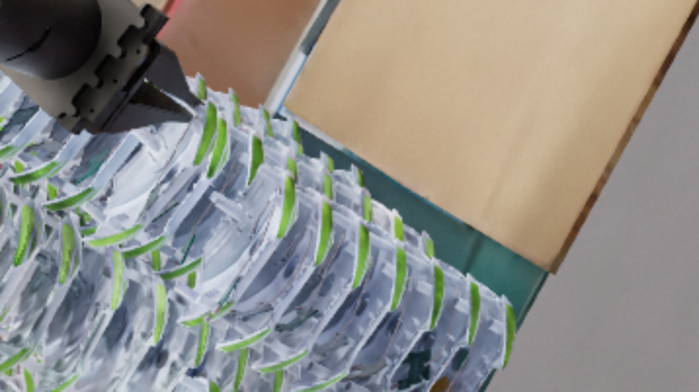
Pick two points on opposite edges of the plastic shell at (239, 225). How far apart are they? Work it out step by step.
True span: about 9.1 cm
Endpoints: (187, 298), (281, 169)
Span in the image = sqrt((281 - 187)^2 + (298 - 169)^2) = 160 px
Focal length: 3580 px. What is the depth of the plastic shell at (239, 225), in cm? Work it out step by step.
Distance from the camera = focal length * true span / span in the image = 3580 * 9.1 / 160 = 203.6 cm
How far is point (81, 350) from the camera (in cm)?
208.6
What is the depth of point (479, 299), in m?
2.004
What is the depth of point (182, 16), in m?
2.375
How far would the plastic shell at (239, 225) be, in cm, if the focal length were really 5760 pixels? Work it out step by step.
Distance from the camera = focal length * true span / span in the image = 5760 * 9.1 / 160 = 327.6 cm
